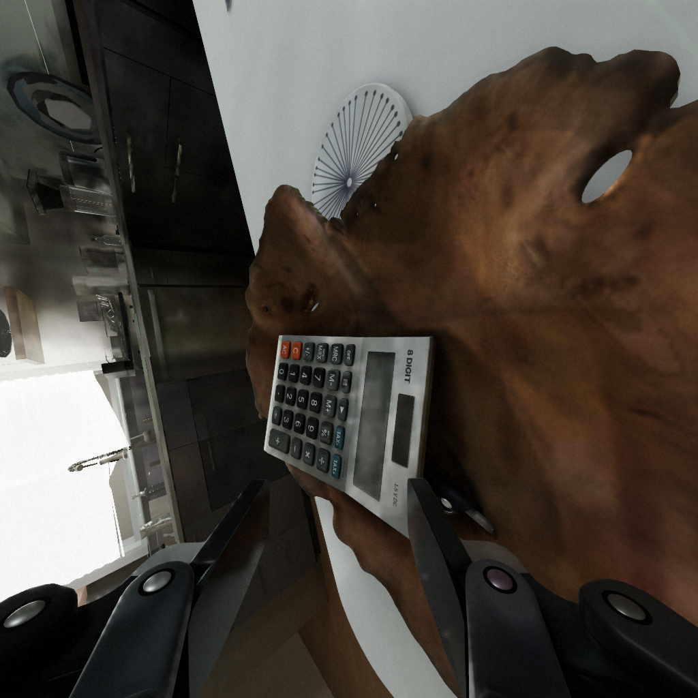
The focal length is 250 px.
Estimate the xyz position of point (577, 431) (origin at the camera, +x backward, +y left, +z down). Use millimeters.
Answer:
(-82, -74, 27)

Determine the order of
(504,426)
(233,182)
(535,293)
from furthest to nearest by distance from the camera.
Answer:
1. (233,182)
2. (504,426)
3. (535,293)

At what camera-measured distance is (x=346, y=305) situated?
7.66 inches

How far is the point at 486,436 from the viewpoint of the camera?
4.71 inches

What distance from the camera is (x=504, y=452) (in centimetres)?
11.2

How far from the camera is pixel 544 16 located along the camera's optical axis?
0.096 metres

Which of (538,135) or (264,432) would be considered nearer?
(538,135)

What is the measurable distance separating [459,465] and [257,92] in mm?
406

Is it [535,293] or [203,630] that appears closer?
[203,630]

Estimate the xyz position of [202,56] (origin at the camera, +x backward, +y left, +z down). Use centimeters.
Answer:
(-77.0, 44.6, -88.8)

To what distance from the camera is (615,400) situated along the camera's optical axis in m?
0.070

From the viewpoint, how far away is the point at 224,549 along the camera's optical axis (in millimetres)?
60

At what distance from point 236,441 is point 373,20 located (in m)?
1.971

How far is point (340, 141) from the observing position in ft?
0.580

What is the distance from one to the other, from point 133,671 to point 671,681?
7.4 cm

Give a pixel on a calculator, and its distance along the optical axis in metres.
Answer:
(360,439), 0.153 metres

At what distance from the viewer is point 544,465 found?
0.315 ft

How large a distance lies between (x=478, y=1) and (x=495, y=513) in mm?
228

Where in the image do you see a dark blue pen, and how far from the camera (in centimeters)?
(465, 501), 12.3 centimeters
